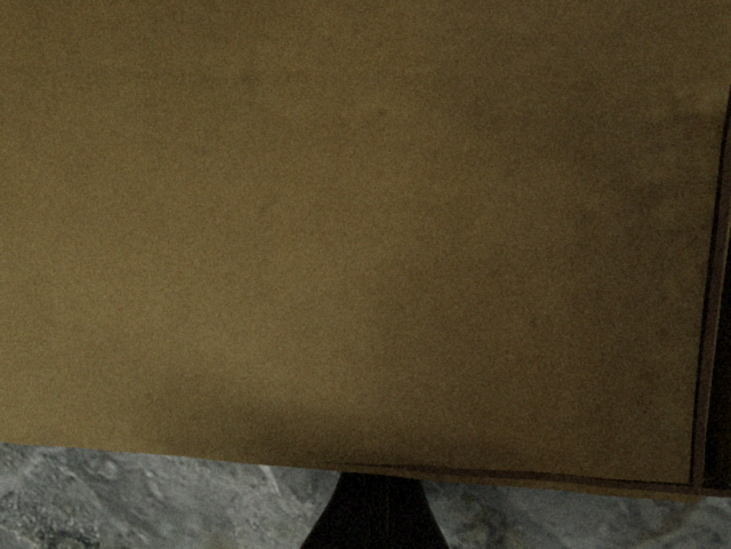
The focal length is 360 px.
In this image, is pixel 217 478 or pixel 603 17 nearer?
pixel 603 17

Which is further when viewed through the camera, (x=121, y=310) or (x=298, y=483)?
(x=298, y=483)

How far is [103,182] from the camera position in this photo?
2.45 inches

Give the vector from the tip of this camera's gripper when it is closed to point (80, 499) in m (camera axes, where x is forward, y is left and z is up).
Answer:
(0.020, 0.100, -0.035)

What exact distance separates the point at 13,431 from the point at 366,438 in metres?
0.07

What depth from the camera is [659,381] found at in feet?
0.19

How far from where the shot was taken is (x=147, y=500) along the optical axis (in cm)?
11.8

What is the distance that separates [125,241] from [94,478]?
0.10 m

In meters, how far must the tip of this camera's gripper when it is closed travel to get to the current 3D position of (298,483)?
0.04

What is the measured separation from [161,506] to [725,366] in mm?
154

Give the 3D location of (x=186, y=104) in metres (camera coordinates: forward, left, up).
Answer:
(0.061, 0.031, 0.029)

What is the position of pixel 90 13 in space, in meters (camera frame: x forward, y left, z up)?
(0.061, 0.047, 0.045)

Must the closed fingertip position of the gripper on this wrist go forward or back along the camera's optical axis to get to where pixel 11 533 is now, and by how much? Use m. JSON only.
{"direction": "forward", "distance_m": 0.023}

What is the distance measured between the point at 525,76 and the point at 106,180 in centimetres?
7.3

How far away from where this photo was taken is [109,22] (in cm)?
6.1

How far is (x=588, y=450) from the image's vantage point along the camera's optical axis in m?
0.06

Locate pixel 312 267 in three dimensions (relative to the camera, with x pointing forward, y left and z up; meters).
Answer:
(0.061, 0.009, 0.001)

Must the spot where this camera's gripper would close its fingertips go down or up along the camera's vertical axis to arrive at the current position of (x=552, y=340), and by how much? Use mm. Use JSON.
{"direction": "up", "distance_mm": 30}

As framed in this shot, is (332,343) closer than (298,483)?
Yes

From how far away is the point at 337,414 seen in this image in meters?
0.06

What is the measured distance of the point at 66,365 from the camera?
0.211 feet

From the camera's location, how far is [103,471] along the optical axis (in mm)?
118

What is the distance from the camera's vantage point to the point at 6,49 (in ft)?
0.20

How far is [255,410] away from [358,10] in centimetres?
7.0

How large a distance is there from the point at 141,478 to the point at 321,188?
0.12m
